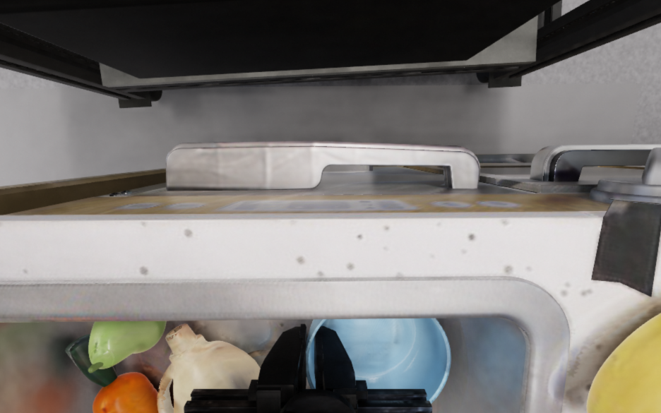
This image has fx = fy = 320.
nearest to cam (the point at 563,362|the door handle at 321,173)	the point at 563,362
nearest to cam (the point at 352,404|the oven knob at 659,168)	the point at 352,404
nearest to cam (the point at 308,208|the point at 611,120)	the point at 308,208
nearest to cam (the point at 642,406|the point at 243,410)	the point at 642,406
